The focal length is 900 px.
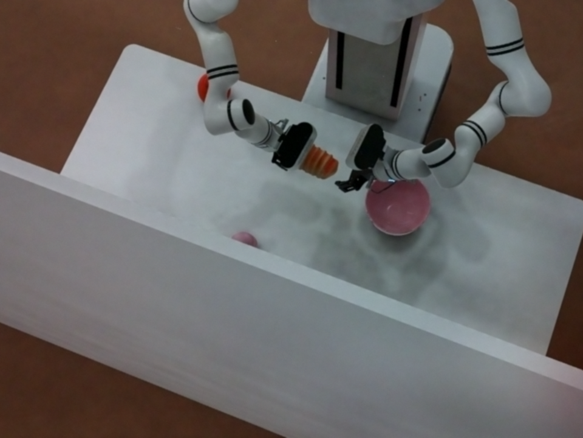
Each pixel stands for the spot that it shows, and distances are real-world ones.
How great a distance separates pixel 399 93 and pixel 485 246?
604mm

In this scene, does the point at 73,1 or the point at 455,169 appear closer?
the point at 455,169

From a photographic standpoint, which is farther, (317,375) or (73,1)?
(73,1)

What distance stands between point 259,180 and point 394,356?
1.305 meters

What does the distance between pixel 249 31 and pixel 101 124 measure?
1.056 metres

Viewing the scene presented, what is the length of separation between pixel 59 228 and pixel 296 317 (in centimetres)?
25.8

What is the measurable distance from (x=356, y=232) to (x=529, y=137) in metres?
1.115

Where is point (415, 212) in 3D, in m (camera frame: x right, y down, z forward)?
(0.287, -0.015, 2.081)

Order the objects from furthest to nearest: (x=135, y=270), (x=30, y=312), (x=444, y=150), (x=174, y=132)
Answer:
1. (x=174, y=132)
2. (x=30, y=312)
3. (x=444, y=150)
4. (x=135, y=270)

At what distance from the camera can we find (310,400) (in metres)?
1.497

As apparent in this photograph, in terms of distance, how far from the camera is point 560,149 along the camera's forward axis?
293.3cm

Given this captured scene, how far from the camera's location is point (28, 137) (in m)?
2.999

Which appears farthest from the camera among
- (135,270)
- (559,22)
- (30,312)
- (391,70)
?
(559,22)

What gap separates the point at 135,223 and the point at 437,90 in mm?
2036

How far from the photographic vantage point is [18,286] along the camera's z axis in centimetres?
159.8

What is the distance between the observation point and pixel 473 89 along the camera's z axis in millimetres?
3012

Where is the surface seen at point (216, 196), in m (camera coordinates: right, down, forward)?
(-0.177, -0.054, 2.123)

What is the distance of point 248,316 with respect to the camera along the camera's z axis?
965 millimetres

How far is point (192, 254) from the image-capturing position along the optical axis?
0.783m

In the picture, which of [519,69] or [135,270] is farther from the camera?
[519,69]

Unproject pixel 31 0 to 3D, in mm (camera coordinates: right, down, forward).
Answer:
(-916, -769, 3171)

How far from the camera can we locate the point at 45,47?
3109 millimetres

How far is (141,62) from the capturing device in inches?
88.32
